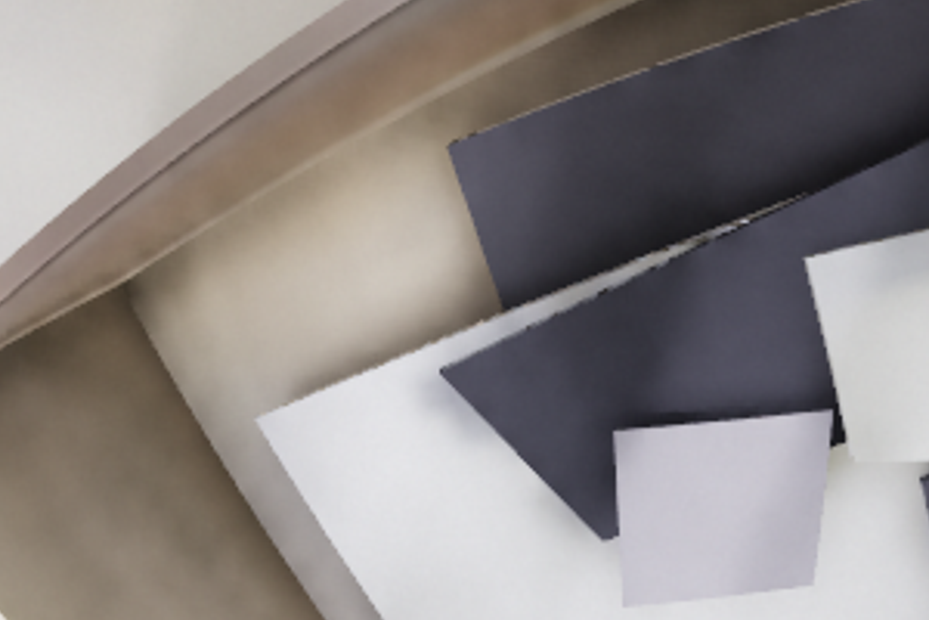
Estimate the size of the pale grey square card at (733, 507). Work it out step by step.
True size ≈ 3.8 cm
Edges: (619, 519), (823, 499)
Apparent size = √((823 − 619)² + (519 − 499)²) = 205 px
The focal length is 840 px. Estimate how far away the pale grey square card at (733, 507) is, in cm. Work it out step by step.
Depth = focal length × true size ÷ apparent size = 840 × 3.8 ÷ 205 = 15.6 cm
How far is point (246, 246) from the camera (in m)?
0.154
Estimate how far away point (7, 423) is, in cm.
10.8
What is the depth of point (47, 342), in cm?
12.6
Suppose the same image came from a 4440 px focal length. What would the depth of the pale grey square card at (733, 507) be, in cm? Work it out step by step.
Depth = focal length × true size ÷ apparent size = 4440 × 3.8 ÷ 205 = 82.3 cm
